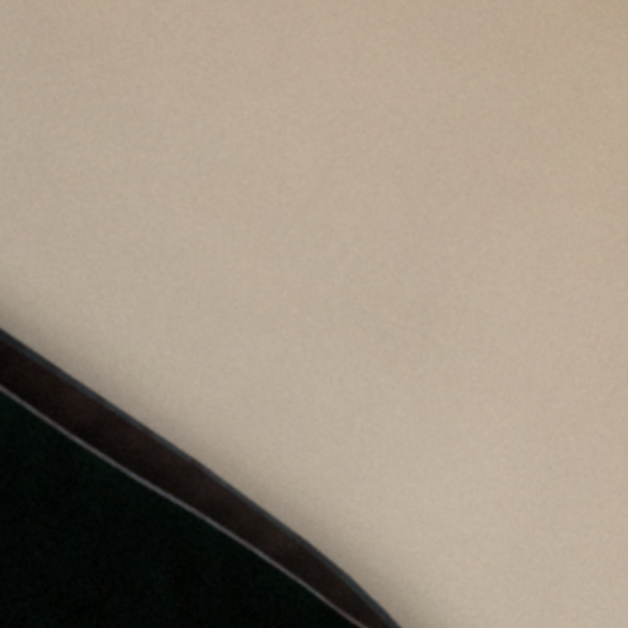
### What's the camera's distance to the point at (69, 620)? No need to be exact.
Seen from the camera, the point at (69, 620) lies at a depth of 0.14 metres.

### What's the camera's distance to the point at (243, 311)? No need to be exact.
Seen from the camera, the point at (243, 311) lies at a depth of 0.15 metres.

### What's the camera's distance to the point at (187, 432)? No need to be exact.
Seen from the camera, the point at (187, 432) lies at a depth of 0.15 metres.

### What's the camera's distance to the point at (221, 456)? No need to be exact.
Seen from the camera, the point at (221, 456) lies at a depth of 0.15 metres.

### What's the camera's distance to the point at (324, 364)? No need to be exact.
Seen from the camera, the point at (324, 364) lies at a depth of 0.15 metres.

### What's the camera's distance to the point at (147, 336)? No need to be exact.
Seen from the camera, the point at (147, 336) lies at a depth of 0.15 metres.

